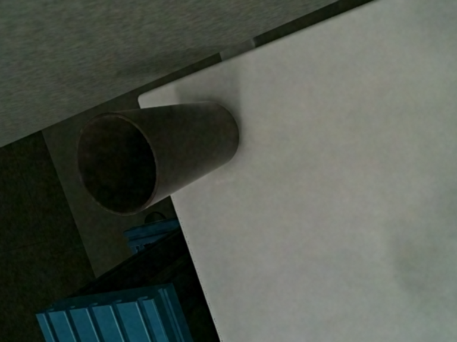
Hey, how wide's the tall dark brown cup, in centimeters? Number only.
7.3
